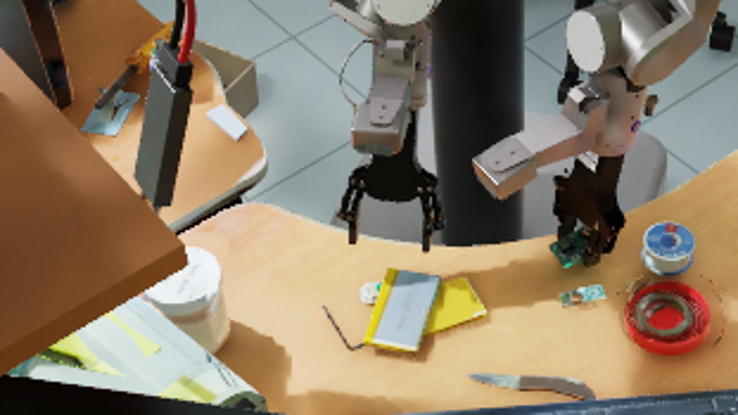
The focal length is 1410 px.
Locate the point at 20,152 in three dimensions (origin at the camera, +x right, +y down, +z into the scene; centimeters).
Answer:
(-20.9, -3.3, 84.9)

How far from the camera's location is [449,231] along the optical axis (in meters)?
2.110

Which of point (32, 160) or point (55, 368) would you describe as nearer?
point (32, 160)

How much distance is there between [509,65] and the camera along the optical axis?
186.6 cm

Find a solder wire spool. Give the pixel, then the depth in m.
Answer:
(665,257), 1.473 m

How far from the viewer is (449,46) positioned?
183.9 cm

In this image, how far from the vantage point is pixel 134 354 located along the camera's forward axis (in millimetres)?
1268

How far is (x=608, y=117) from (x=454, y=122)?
0.591 meters

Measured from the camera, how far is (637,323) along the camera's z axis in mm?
1441

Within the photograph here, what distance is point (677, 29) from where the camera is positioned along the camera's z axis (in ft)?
4.175

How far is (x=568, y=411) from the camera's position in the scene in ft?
4.448

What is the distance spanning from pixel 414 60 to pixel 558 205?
0.796 feet

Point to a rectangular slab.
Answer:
(411,297)

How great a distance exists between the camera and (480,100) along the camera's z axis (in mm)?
1892

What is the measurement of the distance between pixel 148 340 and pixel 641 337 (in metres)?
0.494

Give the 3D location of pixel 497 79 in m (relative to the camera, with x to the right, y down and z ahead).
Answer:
(0.169, -0.169, 1.871)

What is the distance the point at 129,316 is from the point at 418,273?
0.338 m
